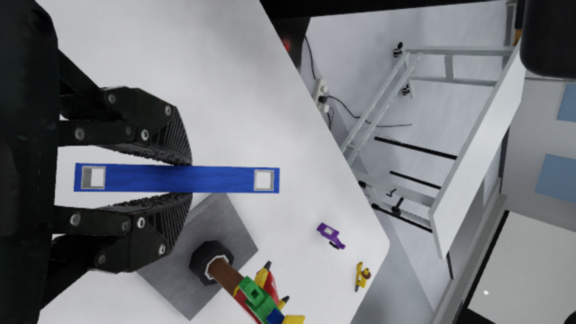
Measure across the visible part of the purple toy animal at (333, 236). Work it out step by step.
Physical span ≈ 6.2 cm
Opposite edges: (320, 223), (344, 247)
Span in the image = √((344 − 320)² + (247 − 223)²) = 34 px
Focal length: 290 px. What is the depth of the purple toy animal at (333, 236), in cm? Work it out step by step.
Distance = focal length × physical span / span in the image = 290 × 6.2 / 34 = 52.9 cm
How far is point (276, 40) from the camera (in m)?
0.365
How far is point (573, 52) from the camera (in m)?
0.337
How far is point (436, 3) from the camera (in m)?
0.563
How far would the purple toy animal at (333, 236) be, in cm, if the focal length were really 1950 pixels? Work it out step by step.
Distance = focal length × physical span / span in the image = 1950 × 6.2 / 34 = 355.6 cm
